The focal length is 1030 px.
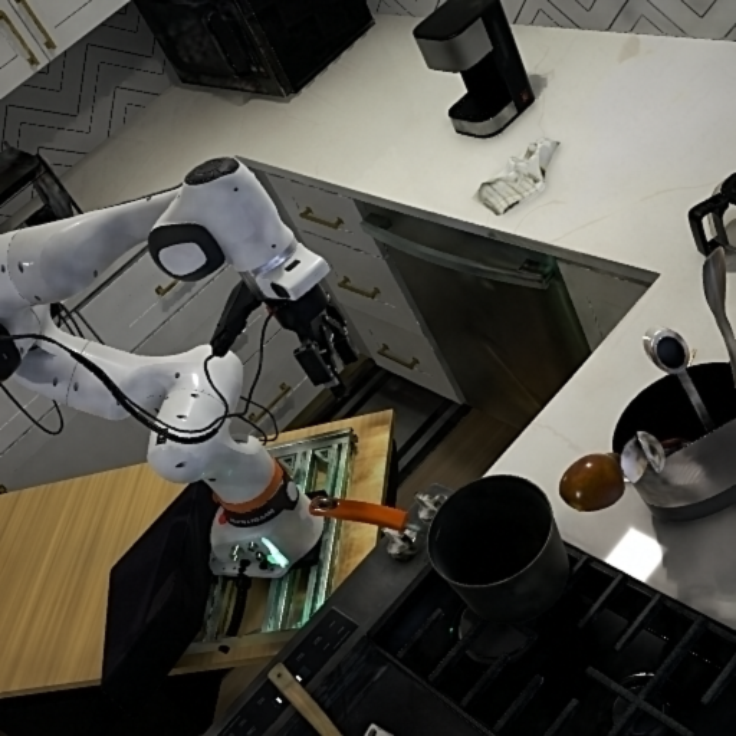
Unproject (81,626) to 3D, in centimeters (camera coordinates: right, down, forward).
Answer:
(-55.2, 49.7, 197.6)

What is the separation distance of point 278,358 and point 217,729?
1.620 metres

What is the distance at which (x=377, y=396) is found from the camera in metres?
3.196

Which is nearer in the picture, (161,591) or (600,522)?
(600,522)

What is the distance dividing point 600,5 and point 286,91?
0.862m

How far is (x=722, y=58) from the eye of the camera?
2.065m

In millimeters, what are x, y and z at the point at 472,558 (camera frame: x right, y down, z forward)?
(143, 261, 1409)

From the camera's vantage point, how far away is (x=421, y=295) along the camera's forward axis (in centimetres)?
252.0

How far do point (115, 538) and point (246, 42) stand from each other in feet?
4.366

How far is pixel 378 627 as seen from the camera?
1404 mm

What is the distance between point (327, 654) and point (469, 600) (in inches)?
10.36

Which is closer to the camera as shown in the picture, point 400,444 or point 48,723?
point 48,723

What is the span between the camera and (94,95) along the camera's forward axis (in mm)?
3048

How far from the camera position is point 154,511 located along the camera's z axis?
2133 millimetres

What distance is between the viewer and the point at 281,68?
270.1 cm

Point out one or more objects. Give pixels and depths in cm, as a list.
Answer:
- dish towel (521, 173): 203.4 cm
- coffee machine (450, 26): 208.3 cm
- silvery utensil (653, 457): 117.0 cm
- brown wooden spoon (592, 473): 118.6 cm
- black stovetop grate (647, 693): 118.4 cm
- dark utensil (712, 293): 125.2 cm

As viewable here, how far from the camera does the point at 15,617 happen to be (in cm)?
207.0

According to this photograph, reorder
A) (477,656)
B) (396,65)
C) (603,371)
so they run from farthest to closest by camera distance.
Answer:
1. (396,65)
2. (603,371)
3. (477,656)
